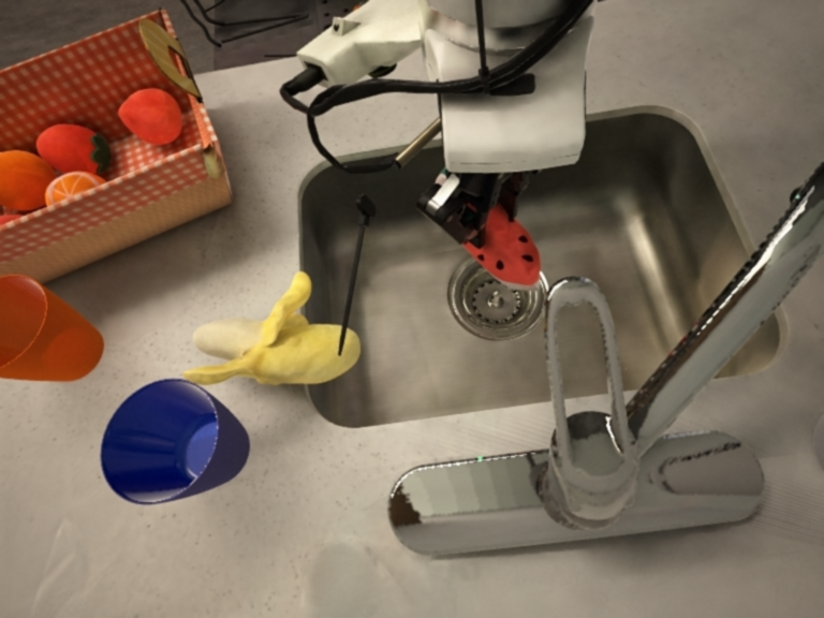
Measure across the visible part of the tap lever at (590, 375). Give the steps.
Physical size ≈ 12.9 cm
Opposite edges: (588, 278), (595, 520)
Size in the image = √((595 - 588)² + (520 - 278)²) = 242 px
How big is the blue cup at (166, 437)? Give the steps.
Physical size ≈ 7.9 cm
Opposite edges: (141, 387), (195, 494)
Size in the image = √((195 - 141)² + (494 - 387)²) = 120 px
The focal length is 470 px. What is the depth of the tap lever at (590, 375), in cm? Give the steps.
Distance from the camera = focal length · physical size / size in the image = 470 · 12.9 / 242 = 25.1 cm
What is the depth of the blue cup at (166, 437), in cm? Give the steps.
Distance from the camera = focal length · physical size / size in the image = 470 · 7.9 / 120 = 30.9 cm
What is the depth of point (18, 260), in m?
0.40
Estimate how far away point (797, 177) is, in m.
0.41
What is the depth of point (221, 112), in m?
0.51
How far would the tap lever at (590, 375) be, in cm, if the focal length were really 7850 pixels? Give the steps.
Distance from the camera = focal length · physical size / size in the image = 7850 · 12.9 / 242 = 418.5 cm
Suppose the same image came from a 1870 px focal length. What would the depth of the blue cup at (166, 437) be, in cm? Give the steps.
Distance from the camera = focal length · physical size / size in the image = 1870 · 7.9 / 120 = 123.1 cm
